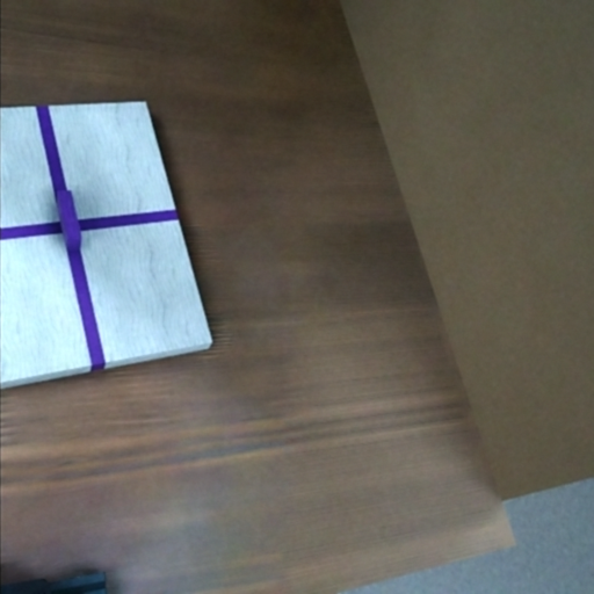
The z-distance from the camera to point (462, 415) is 32.1 inches.
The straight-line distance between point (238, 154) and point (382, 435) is 14.8 inches.
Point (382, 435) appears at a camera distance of 30.4 inches.
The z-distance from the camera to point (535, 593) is 61.3 inches.
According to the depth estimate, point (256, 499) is 27.6 inches from the camera.
